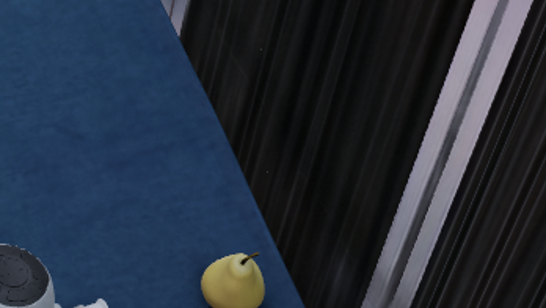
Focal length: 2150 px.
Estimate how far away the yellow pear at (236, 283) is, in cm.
246.2
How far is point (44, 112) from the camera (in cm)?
262.3
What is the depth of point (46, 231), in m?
2.52
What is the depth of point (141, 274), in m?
2.50
